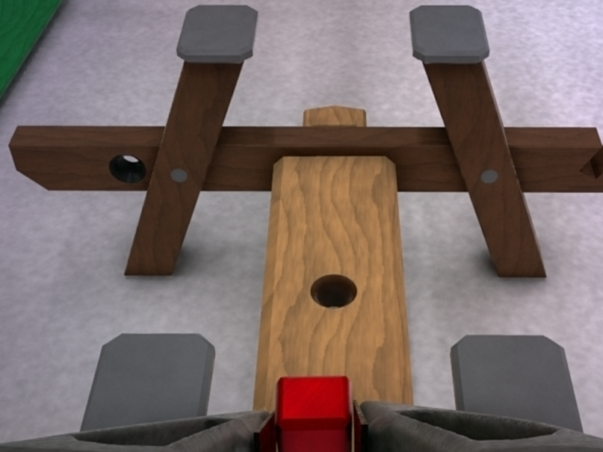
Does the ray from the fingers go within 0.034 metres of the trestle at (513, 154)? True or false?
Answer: False
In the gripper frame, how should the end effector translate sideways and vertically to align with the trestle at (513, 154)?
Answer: 56 millimetres right, then 39 millimetres up
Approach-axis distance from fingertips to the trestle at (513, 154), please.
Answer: 123 millimetres
